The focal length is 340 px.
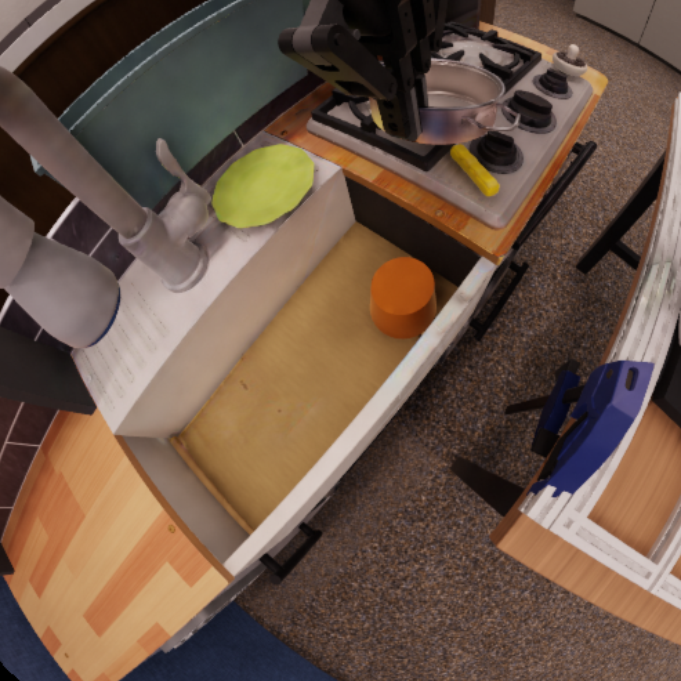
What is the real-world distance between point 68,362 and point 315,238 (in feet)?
0.949

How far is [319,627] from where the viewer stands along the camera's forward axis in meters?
0.628

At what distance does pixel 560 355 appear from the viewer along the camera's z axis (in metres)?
0.689

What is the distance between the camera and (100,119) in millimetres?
151

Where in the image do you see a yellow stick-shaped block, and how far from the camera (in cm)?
[470, 163], 23.2 cm

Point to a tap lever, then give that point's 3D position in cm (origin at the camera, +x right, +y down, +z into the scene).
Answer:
(191,195), at (-11.8, -11.0, 23.4)

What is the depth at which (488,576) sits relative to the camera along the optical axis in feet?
1.956

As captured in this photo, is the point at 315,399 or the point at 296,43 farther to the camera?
the point at 315,399

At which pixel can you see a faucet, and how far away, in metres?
(15, 260), 0.070 metres

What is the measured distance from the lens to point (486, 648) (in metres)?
0.538

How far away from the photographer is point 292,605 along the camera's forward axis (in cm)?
65.4

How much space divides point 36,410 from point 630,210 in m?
0.953

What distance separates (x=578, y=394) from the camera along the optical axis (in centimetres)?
20.1

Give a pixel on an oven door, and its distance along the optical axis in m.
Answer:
(485, 296), 0.579 m

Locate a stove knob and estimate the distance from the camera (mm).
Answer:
(496, 151), 229 mm

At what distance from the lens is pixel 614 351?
0.636 feet

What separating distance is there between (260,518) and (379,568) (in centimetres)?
50.6

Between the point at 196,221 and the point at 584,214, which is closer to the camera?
the point at 196,221

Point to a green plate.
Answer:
(274, 185)

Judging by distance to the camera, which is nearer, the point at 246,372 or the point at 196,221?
the point at 196,221

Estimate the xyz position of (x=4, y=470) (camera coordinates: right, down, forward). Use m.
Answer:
(-0.375, 0.153, 0.235)

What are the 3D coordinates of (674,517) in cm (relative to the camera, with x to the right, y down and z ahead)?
(25.1, 14.4, 14.9)

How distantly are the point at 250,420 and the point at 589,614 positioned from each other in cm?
93.8
